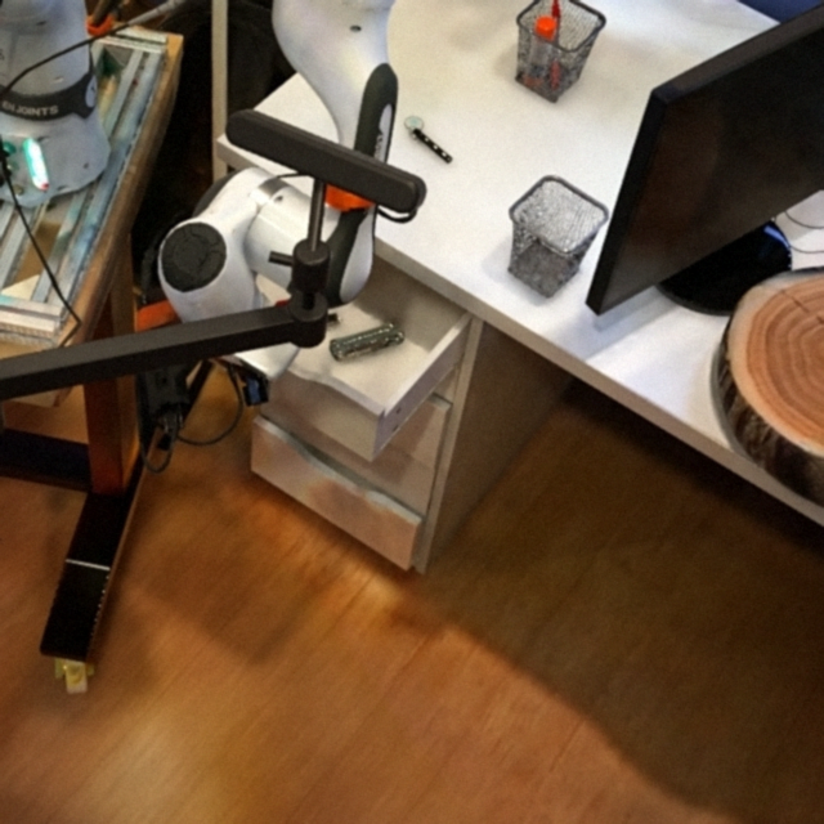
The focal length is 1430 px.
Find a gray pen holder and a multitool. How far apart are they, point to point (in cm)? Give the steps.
Gray pen holder: pixel (587, 44), depth ≈ 192.6 cm
Multitool: pixel (352, 348), depth ≈ 185.6 cm
Difference across the image ≈ 51.9 cm
Depth difference = 192.6 − 185.6 = 7.0 cm
Distance = √(difference across the image² + depth difference²) = √(51.9² + 7.0²) = 52.4 cm
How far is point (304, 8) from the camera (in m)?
1.320
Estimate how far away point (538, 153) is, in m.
1.926
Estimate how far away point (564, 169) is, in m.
1.914
